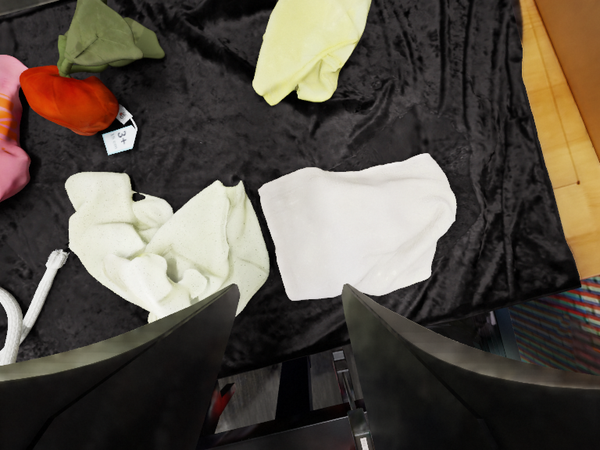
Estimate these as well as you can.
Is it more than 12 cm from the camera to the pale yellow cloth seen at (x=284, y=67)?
yes
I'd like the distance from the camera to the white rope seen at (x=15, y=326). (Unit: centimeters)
29.5 cm
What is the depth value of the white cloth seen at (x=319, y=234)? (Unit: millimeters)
297 mm
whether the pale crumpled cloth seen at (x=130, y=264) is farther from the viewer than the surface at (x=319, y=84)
no
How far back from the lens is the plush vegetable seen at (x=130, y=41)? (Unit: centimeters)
23.7 cm
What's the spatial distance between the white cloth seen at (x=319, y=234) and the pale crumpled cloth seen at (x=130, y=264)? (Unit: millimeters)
235 mm
